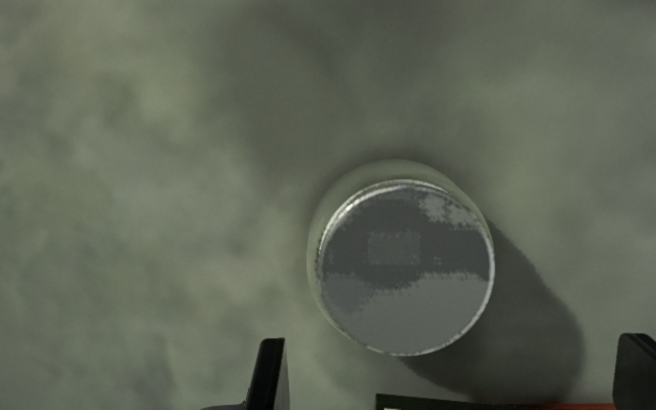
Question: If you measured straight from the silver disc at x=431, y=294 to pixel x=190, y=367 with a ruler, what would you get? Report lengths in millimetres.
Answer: 136 mm

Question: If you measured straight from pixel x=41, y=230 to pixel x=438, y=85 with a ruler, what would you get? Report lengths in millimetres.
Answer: 189 mm

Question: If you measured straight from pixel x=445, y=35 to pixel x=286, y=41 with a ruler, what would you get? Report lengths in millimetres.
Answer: 67 mm

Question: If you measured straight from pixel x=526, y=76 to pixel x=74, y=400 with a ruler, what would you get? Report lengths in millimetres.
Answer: 260 mm

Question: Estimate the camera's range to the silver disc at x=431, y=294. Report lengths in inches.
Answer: 8.4 in

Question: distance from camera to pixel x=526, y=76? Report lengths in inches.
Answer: 10.1 in

